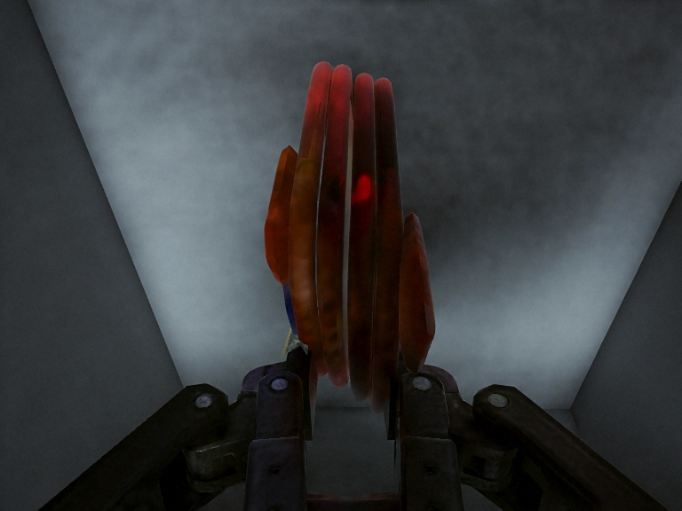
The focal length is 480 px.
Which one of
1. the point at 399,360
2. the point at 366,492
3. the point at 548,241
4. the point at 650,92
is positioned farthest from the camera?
the point at 366,492

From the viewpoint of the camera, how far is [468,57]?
0.746 ft

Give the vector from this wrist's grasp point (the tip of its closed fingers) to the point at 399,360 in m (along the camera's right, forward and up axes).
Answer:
(0.014, -0.033, -0.004)

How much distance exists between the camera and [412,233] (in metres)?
0.117

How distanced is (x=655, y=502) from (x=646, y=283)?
0.245 metres

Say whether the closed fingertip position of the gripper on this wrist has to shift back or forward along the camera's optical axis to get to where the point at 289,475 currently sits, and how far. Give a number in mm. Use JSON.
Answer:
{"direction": "back", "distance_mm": 76}

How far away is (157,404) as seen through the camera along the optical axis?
1.162 feet

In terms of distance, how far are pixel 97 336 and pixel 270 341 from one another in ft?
0.414

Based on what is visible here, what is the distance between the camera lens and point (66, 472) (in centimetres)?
24.4

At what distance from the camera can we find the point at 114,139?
0.260 m

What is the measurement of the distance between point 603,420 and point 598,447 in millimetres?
23

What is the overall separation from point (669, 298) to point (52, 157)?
0.341 metres

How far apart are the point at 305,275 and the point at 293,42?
15.1cm

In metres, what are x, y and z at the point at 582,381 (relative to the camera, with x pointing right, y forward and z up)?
(0.194, 0.385, -0.101)

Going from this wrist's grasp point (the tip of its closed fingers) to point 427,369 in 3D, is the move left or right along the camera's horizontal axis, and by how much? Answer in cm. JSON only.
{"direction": "right", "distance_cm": 2.3}

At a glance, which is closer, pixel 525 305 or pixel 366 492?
pixel 525 305

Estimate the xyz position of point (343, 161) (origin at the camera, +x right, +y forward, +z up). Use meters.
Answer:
(0.001, 0.130, 0.026)

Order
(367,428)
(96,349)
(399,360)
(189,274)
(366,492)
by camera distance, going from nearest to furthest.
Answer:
1. (399,360)
2. (96,349)
3. (189,274)
4. (366,492)
5. (367,428)

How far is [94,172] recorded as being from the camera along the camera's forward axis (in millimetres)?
271

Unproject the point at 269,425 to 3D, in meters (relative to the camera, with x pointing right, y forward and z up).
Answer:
(-0.016, 0.111, -0.039)

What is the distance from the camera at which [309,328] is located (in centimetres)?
13.1

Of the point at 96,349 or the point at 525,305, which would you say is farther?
the point at 525,305

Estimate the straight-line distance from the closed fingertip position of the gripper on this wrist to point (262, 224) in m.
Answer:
0.142

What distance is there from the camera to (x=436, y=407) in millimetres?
116

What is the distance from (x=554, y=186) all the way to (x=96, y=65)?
24.9cm

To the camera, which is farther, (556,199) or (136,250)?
(136,250)

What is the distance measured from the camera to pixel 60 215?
0.789 feet
